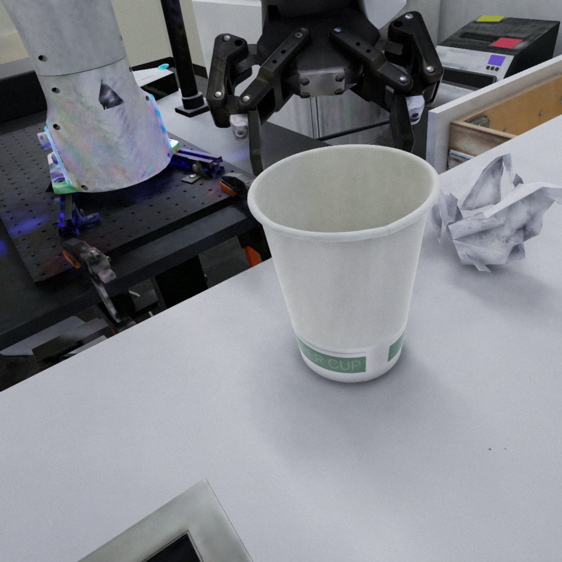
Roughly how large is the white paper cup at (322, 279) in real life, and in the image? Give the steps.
Physical size ≈ 12.0 cm
Endpoints: (303, 358), (355, 144)
Apparent size = √((355 − 303)² + (358 − 144)²) = 220 px
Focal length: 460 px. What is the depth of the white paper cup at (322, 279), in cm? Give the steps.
Distance from the camera = focal length × physical size / apparent size = 460 × 12.0 / 220 = 25.1 cm
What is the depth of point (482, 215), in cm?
28.3
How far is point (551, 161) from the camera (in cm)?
42.6
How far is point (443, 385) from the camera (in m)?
0.247
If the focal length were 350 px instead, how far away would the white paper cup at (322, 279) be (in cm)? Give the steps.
Distance from the camera = focal length × physical size / apparent size = 350 × 12.0 / 220 = 19.1 cm
